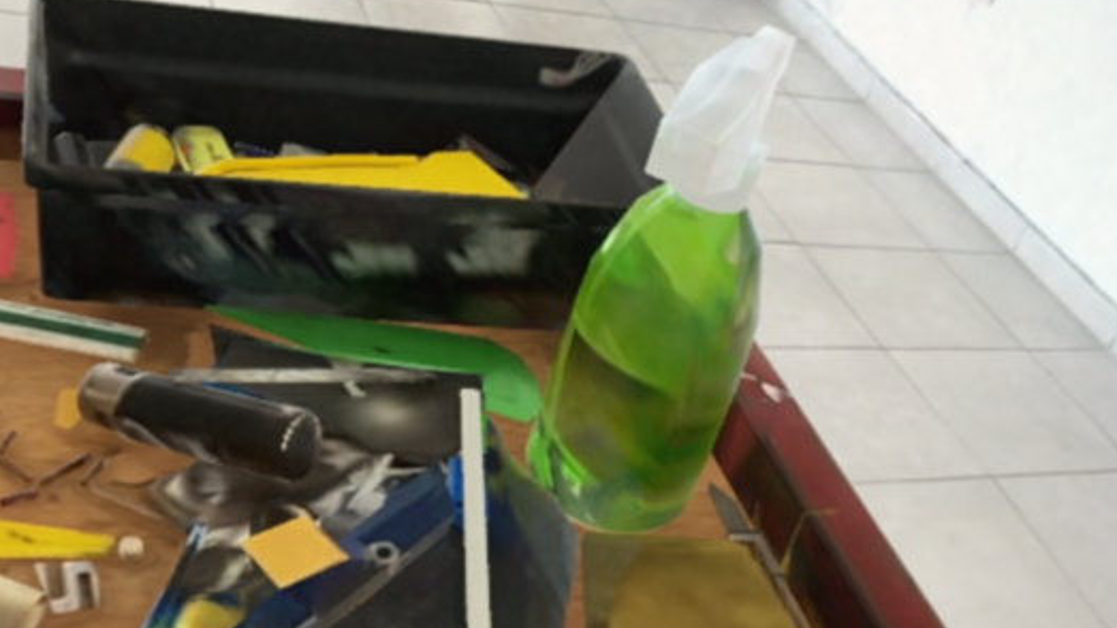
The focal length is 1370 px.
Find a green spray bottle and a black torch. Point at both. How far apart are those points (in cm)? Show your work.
Green spray bottle: at (639, 406), depth ≈ 54.1 cm
Black torch: at (300, 432), depth ≈ 51.1 cm
Offset in the image plane ≈ 12.7 cm
Depth offset = 54.1 − 51.1 = 3.0 cm
Distance = √(offset in the image plane² + depth offset²) = √(12.7² + 3.0²) = 13.0 cm
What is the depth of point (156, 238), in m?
0.589
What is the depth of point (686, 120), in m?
0.473
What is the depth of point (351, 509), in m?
0.510
